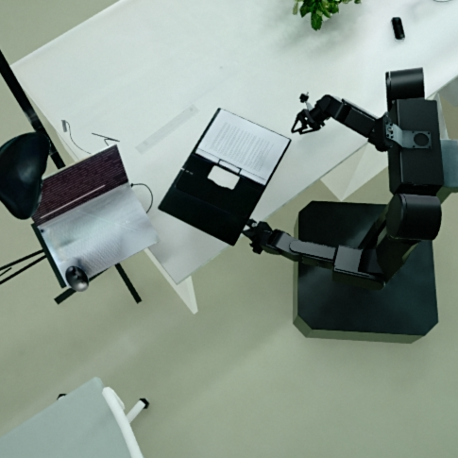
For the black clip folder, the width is 1 ft.
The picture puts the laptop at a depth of 7 ft.
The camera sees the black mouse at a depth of 6 ft.
